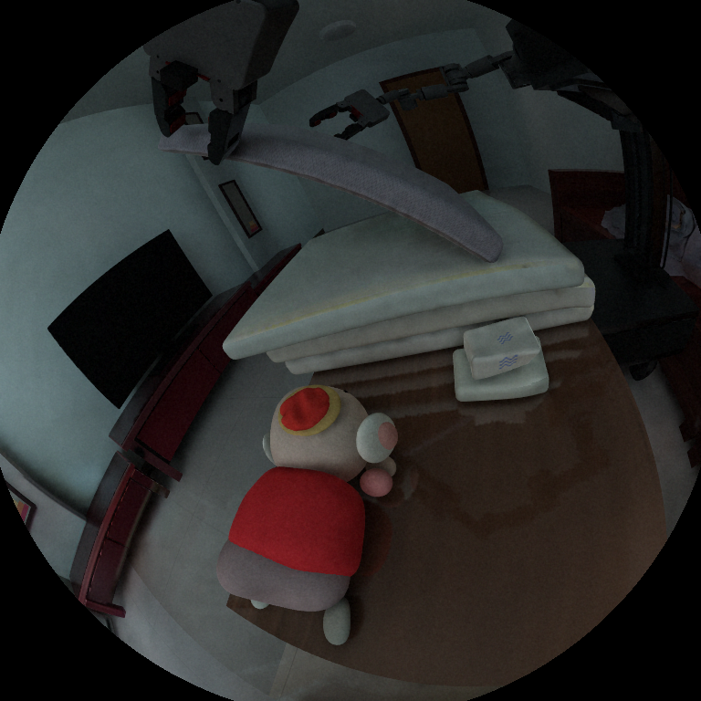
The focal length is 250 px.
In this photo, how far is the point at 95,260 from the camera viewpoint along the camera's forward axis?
1069 mm

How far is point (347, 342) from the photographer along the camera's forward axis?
533mm

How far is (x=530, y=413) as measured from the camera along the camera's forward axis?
1.101ft

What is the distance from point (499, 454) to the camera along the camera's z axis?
0.318 metres

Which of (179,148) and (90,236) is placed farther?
(90,236)

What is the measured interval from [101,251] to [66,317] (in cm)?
62.8

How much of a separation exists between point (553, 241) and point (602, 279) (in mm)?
423

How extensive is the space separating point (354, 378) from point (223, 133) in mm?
525

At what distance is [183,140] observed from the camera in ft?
0.902

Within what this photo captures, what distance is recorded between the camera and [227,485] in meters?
1.039

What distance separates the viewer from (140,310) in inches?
51.04

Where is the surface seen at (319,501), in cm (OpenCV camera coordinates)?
(-3.5, 16.8, 24.8)

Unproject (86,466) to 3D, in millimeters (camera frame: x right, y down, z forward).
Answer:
(-1705, 751, 870)

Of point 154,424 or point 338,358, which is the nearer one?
point 338,358

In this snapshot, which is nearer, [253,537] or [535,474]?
[253,537]

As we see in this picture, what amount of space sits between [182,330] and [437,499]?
2.157 m

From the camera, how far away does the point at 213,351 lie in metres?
1.600
